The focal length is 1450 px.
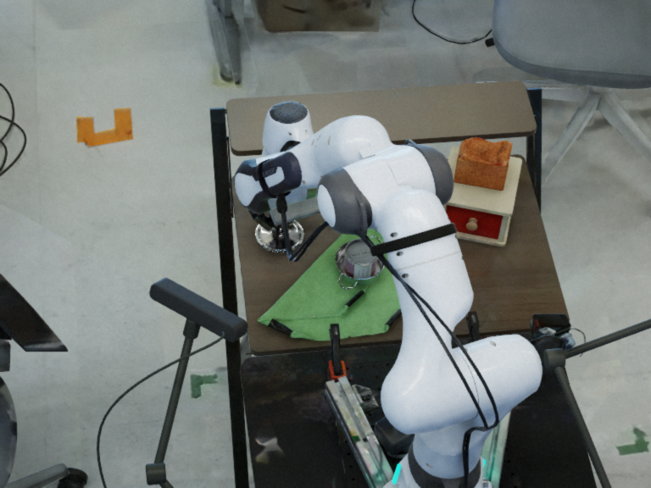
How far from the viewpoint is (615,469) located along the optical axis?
344.8 cm

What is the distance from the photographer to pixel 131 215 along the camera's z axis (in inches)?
151.50

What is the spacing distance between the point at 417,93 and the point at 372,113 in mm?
112

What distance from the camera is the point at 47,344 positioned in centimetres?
260.9

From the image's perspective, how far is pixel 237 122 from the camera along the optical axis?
9.679 ft

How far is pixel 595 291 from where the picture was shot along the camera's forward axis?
3.770 metres

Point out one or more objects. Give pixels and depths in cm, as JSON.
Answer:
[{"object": "steel pot", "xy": [340, 260], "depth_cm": 289.2}]

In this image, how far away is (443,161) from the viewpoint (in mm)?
2257

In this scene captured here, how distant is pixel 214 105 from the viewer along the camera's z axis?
4.105m

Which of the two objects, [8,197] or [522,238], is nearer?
[522,238]

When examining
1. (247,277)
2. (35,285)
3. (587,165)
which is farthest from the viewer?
(587,165)

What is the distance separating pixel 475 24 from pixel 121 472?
1.802 meters

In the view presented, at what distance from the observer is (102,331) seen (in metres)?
3.618

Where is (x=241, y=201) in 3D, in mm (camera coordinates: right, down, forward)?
(-152, -77, 2609)

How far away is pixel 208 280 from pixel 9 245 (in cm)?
52.9

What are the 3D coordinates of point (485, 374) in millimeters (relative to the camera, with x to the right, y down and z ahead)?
(237, 194, 2149)

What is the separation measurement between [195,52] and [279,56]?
0.245 meters
